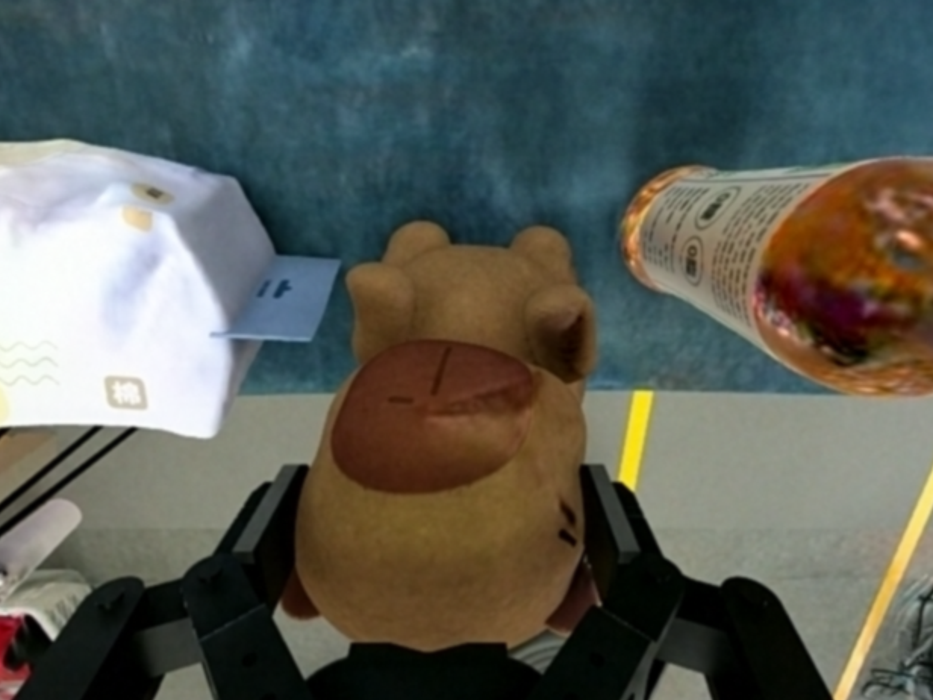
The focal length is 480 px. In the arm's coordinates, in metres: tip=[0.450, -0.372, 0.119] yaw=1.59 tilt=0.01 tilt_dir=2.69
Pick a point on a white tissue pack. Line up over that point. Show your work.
White tissue pack: pixel (184, 285)
Going straight down, the gripper lands at: (456, 329)
Offset right in the picture ≈ -0.093 m
Offset up in the picture ≈ 0.057 m
Picture right, in the arm's axes = (cos(yaw), sin(yaw)) = (cos(1.59), sin(1.59)) = (-0.019, 1.000)
Picture up, in the arm's axes = (-sin(yaw), cos(yaw)) = (-1.000, -0.019)
Move = offset right · picture right + offset up · picture up = -0.093 · (-0.019, 1.000) + 0.057 · (-1.000, -0.019) = (-0.055, -0.094) m
New position = tip + move = (0.450, -0.372) + (-0.055, -0.094) = (0.395, -0.466) m
Distance to move = √((-0.055)² + (-0.094)²) = 0.109 m
Lined up before the move (within 0.02 m)? 0.109 ≥ 0.02, so no
